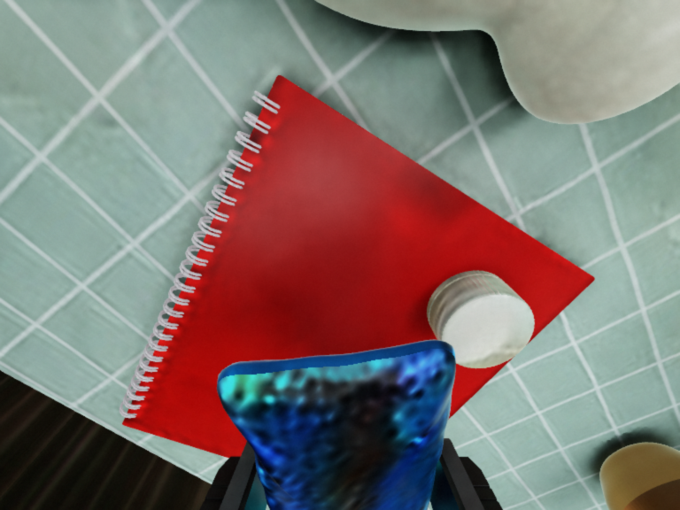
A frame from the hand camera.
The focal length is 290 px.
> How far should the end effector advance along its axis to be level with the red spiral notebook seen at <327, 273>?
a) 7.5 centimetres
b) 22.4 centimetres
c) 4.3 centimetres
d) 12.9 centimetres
c)
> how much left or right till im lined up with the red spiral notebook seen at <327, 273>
0.9 centimetres to the left
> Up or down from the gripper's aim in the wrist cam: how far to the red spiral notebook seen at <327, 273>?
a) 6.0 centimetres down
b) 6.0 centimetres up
b)
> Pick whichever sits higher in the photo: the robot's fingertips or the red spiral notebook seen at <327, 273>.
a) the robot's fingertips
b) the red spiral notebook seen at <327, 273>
b)
